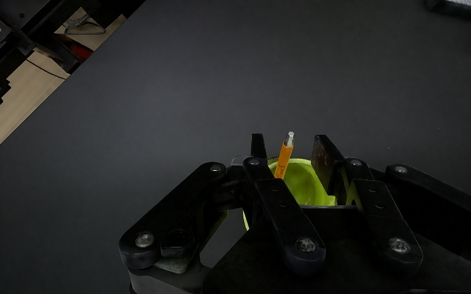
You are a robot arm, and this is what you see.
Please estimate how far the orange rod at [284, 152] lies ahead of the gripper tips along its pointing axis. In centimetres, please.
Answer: 1.2 cm in the pointing direction.
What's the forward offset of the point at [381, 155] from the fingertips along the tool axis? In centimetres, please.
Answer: Roughly 12.1 cm ahead of the tips.
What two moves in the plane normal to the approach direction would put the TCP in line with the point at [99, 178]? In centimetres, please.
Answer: That's 19.9 cm left and 9.4 cm down.
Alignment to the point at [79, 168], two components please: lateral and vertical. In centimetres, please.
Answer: Adjust 22.3 cm left and 8.3 cm down.
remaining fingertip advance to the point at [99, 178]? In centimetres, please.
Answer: Roughly 11.1 cm.
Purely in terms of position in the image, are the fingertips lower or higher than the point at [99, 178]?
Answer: In the image, the fingertips appear higher than the point at [99, 178].
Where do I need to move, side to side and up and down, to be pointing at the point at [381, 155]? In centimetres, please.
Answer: The offset is 13.6 cm right and 6.6 cm down.
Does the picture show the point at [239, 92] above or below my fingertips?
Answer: In the picture, the point at [239, 92] is above the fingertips.
